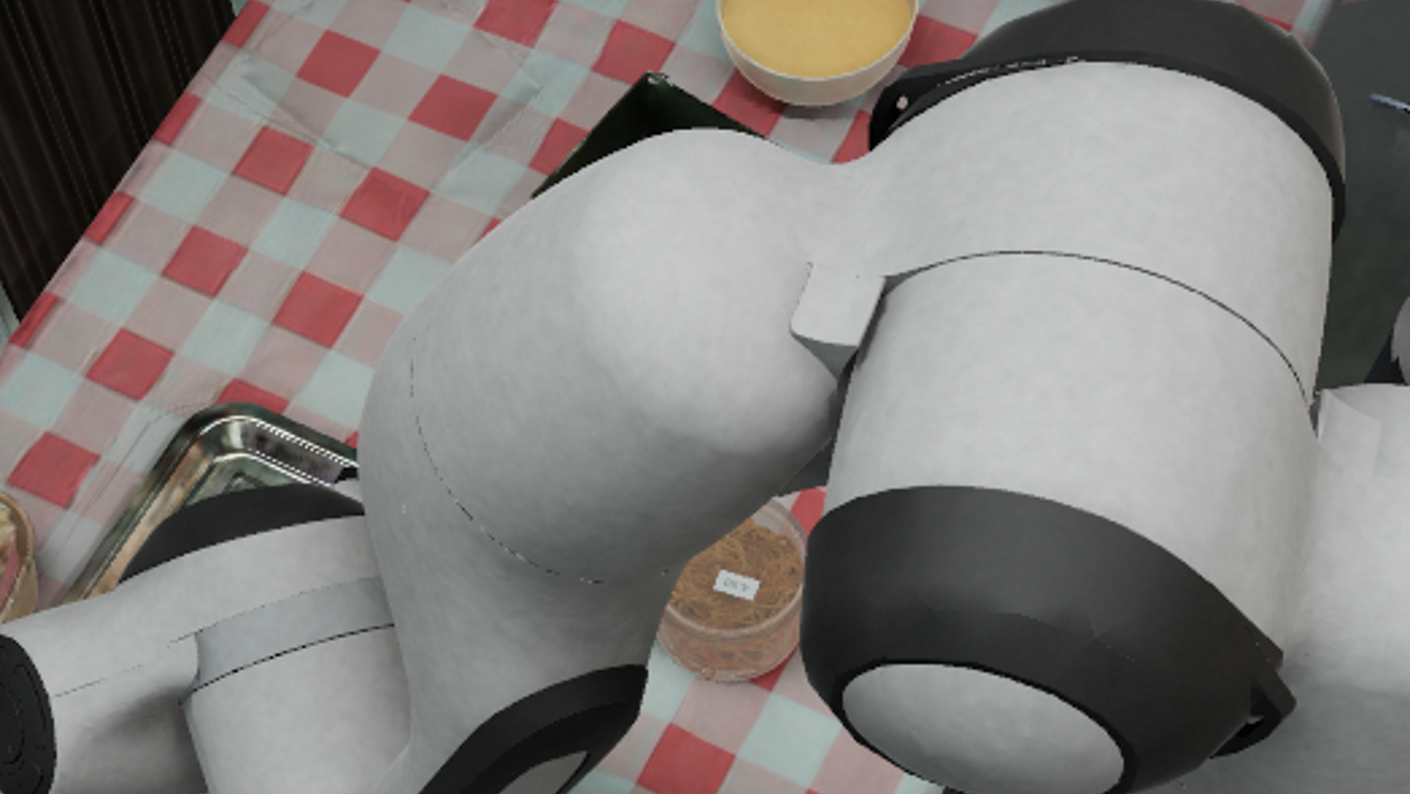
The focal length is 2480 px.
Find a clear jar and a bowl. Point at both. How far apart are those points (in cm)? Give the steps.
Clear jar: pixel (768, 652), depth ≈ 129.5 cm
Bowl: pixel (838, 87), depth ≈ 143.1 cm
Difference across the image ≈ 32.7 cm
Depth difference = 143.1 - 129.5 = 13.6 cm
Straight-line distance = √(difference across the image² + depth difference²) = √(32.7² + 13.6²) = 35.4 cm
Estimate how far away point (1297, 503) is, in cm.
60.0
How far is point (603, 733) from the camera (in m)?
0.775
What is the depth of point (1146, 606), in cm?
55.4
